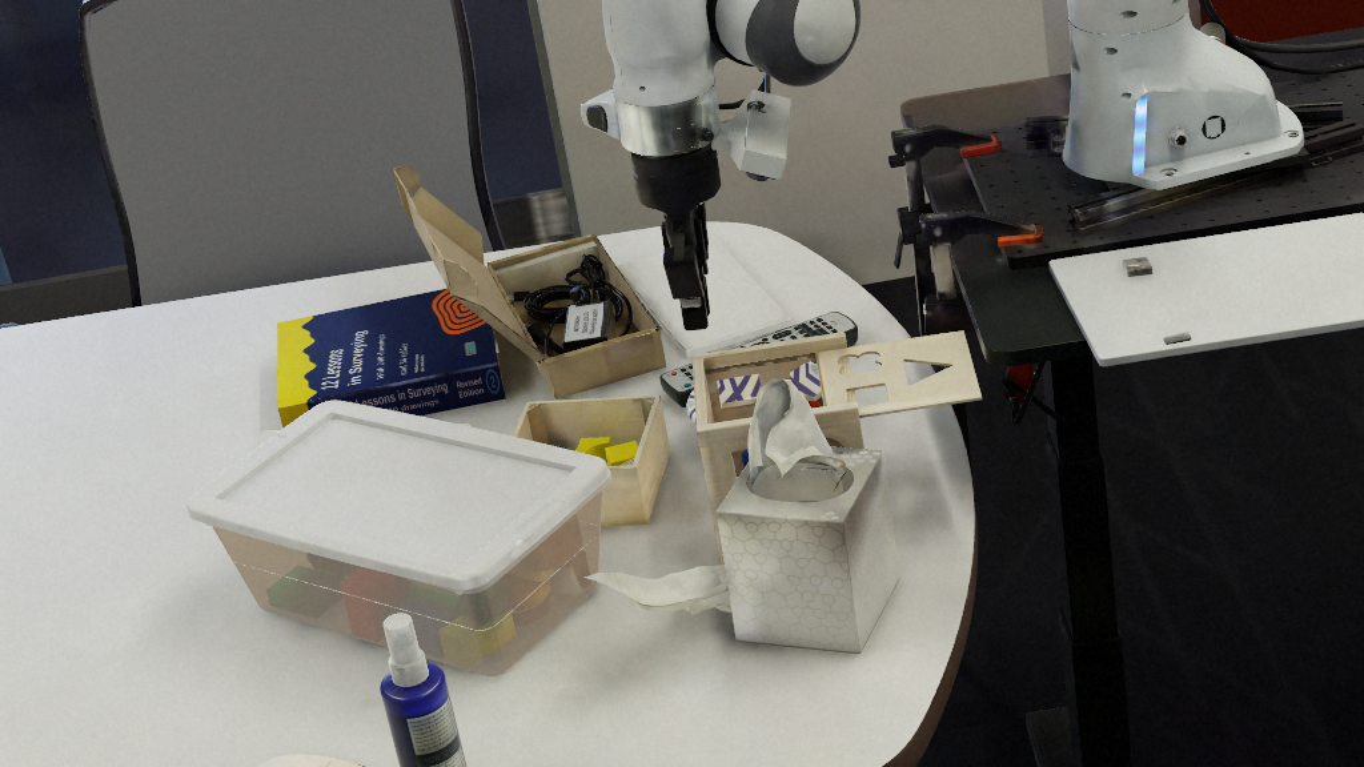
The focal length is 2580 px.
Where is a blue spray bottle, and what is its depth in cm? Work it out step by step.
Location: (424, 707)
Opposite edges: (390, 728), (454, 712)
Size in pixels = sqrt((454 - 390)**2 + (728 - 712)**2) = 66 px
Physical size ~ 4.9 cm
Distance = focal length * physical size / size in pixels = 2580 * 4.9 / 66 = 191.5 cm
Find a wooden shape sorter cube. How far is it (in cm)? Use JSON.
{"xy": [841, 408], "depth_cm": 220.0}
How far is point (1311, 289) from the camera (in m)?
2.226
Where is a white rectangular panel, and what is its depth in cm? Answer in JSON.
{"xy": [1226, 282], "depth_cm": 226.0}
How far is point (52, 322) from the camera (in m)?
2.932
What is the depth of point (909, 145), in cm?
256.0
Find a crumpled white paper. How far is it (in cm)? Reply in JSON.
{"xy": [701, 587], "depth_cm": 215.6}
